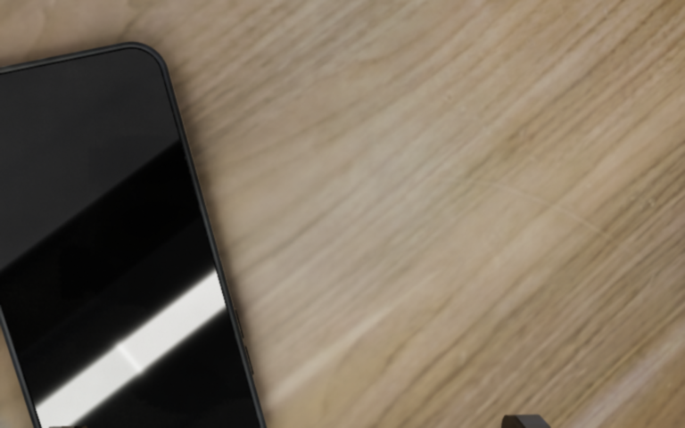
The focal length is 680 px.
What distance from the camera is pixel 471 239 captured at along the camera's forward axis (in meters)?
0.291

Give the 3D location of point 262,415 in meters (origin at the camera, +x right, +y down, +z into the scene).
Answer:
(-0.031, 0.078, 0.260)

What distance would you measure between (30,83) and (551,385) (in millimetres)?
246

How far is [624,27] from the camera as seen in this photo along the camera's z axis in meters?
0.305

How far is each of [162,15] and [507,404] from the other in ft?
0.712

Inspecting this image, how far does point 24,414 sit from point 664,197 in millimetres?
287

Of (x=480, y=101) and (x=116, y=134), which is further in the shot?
(x=480, y=101)

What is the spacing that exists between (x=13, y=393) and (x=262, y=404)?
3.63 inches

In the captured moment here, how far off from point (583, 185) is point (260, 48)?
154mm

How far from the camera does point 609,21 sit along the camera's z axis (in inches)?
11.93

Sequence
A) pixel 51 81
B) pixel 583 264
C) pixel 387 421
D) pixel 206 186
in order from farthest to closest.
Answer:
1. pixel 583 264
2. pixel 387 421
3. pixel 206 186
4. pixel 51 81

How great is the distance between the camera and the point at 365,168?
278 mm

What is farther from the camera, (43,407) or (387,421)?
(387,421)

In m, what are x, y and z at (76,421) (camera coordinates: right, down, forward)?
(-0.096, 0.074, 0.243)

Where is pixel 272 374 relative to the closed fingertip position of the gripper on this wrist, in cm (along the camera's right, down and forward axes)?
(-1.9, 1.3, 12.5)

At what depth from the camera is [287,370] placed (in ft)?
0.897

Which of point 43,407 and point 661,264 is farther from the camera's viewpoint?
point 661,264

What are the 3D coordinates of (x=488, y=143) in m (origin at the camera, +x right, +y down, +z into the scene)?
(0.063, -0.031, 0.291)

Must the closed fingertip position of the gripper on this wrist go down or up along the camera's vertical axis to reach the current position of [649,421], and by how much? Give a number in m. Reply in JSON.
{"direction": "down", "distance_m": 0.046}

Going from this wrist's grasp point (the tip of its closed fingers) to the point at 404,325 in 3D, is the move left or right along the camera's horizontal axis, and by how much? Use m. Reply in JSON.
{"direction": "right", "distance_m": 0.035}

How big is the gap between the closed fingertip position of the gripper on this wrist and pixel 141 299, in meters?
0.119

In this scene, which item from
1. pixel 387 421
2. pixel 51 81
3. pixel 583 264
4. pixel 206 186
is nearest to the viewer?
pixel 51 81

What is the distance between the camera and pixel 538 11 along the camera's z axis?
0.294 meters

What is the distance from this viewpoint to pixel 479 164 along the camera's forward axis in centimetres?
29.0

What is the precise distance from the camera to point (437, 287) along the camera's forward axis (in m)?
0.288

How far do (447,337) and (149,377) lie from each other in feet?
0.405

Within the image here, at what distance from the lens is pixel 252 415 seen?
25.9 cm
